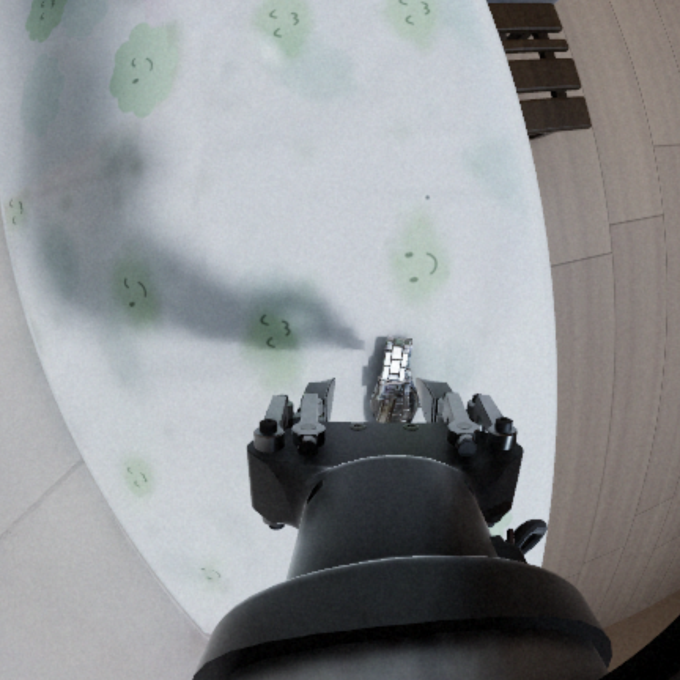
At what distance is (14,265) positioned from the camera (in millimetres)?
284

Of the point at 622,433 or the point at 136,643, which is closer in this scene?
the point at 136,643

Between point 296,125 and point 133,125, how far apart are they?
0.446ft

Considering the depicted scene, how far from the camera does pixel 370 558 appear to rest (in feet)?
0.19

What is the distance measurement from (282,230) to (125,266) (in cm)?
13.8

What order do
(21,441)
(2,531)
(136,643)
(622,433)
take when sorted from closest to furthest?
(2,531) < (21,441) < (136,643) < (622,433)

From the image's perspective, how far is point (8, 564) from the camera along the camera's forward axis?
215 mm

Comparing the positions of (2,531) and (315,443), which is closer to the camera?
(315,443)

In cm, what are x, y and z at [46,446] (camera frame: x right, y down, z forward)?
(-30.2, 12.0, 30.9)

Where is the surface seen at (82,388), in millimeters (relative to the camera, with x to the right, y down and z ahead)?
(-252, 54, 319)

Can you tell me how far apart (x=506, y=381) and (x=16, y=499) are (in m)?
0.45

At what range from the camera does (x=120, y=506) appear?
0.37 metres

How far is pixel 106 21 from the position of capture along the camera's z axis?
205 millimetres

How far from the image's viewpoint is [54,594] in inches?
9.93

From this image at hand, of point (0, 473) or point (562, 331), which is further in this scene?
point (562, 331)

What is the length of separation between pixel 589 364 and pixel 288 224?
87.8 centimetres

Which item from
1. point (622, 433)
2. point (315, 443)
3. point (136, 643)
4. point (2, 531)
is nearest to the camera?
point (315, 443)

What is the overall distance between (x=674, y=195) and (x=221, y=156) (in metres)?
1.05

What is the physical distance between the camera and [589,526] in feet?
3.30

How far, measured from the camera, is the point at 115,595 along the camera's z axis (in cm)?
33.4

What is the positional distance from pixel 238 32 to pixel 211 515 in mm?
437

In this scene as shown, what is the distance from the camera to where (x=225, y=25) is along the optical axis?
0.686 feet

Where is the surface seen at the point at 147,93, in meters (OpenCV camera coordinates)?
(-0.153, -0.188, 0.229)
